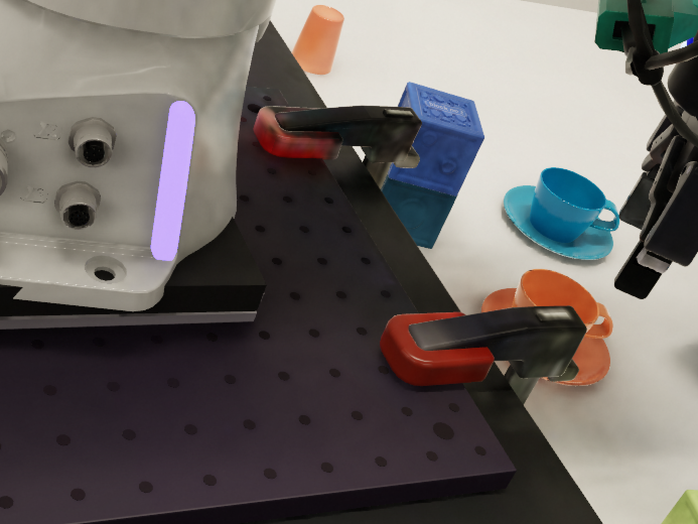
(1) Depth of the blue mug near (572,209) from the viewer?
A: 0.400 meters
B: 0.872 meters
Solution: B
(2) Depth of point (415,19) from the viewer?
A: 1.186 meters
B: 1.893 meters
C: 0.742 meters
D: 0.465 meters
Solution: A
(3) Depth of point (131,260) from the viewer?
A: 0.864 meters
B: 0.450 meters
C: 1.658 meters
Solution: B
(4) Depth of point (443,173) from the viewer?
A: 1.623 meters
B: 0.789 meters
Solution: B
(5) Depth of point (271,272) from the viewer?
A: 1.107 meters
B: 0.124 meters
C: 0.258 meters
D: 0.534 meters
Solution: D
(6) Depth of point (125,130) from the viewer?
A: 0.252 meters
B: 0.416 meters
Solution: B
